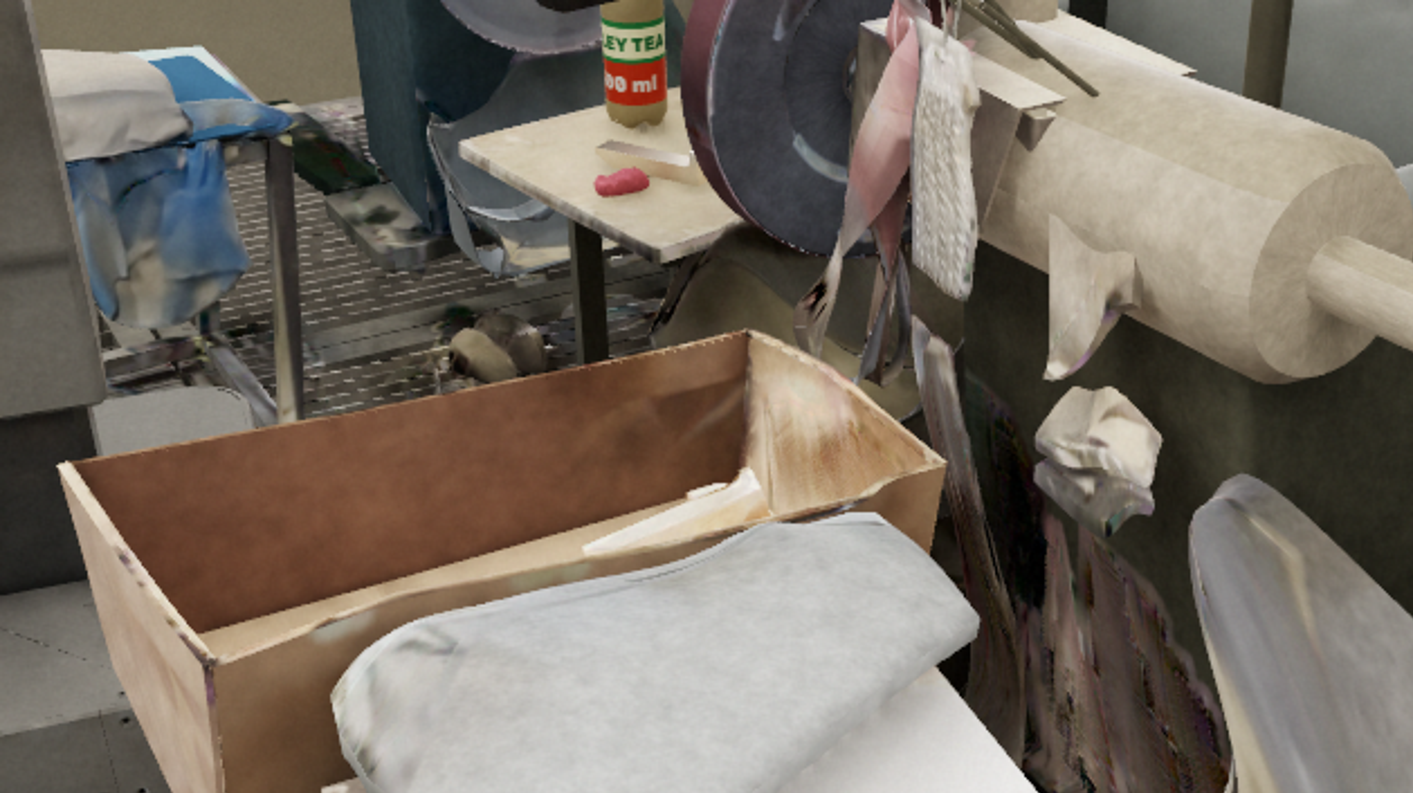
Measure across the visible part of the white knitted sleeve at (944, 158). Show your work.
True span: about 17.9 cm
Edge pixels: (940, 287), (948, 35)
Span in the image = sqrt((948 - 940)^2 + (287 - 35)^2) = 252 px
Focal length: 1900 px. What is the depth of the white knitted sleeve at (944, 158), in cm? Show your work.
Depth = focal length * true span / span in the image = 1900 * 17.9 / 252 = 135.0 cm
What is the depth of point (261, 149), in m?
1.97
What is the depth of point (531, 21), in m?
2.27
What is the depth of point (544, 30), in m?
2.29
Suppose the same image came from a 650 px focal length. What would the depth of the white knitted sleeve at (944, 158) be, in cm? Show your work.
Depth = focal length * true span / span in the image = 650 * 17.9 / 252 = 46.2 cm
